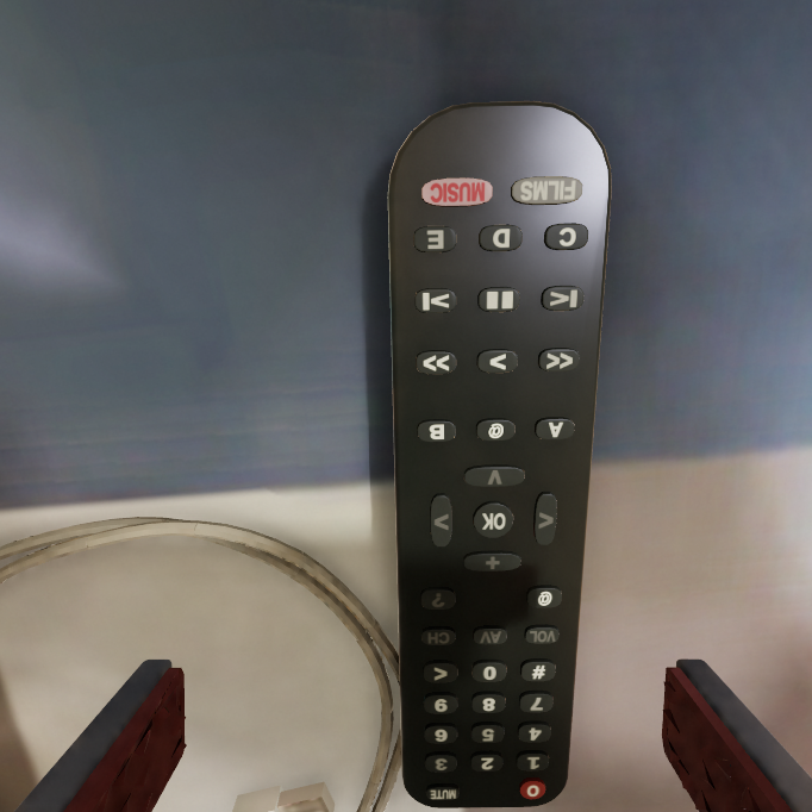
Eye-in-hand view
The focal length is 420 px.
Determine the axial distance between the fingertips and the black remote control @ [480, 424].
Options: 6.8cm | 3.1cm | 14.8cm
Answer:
3.1cm
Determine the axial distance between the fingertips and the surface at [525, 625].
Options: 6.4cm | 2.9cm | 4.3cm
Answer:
4.3cm
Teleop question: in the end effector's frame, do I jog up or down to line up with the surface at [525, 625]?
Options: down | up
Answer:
down
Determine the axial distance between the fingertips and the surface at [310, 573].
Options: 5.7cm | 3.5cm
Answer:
5.7cm
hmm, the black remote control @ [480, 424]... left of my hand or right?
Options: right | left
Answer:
right
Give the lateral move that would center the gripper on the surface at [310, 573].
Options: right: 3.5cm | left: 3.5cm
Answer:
left: 3.5cm
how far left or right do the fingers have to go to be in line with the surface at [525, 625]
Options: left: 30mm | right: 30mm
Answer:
right: 30mm
